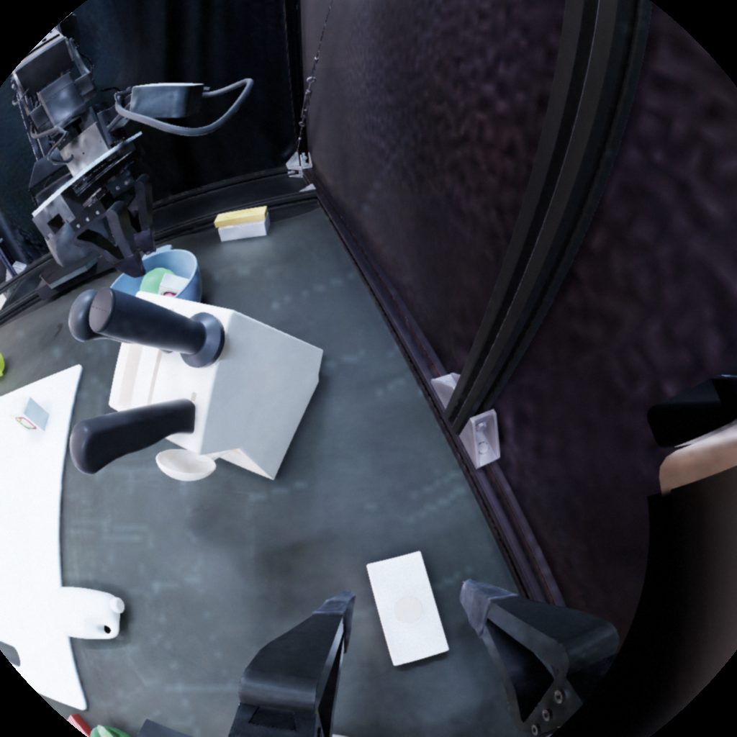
[request] Could you figure out which of the white sushi slice located at (x=24, y=417) and the yellow block located at (x=249, y=222) is farther away?
[reply] The yellow block.
[request] What's the straight distance from the yellow block located at (x=249, y=222) over to the toy sharpening steel located at (x=203, y=338)? (in cm)
[reply] 35.3 centimeters.
[request] what is distance of the surface at (x=155, y=185) to the camera
(in cm)
[reply] 48.6 centimeters.
[request] Is it more than 20 centimeters from the camera to the surface at (x=574, y=129)?
[reply] No.
[request] Compute the depth difference, the toy sharpening steel located at (x=203, y=338) minus the toy knife located at (x=146, y=423). (in cm)
[reply] 2.2 centimeters.
[request] Can you tell if the surface at (x=206, y=233) is closer to the camera than the surface at (x=293, y=391)?
[reply] No.
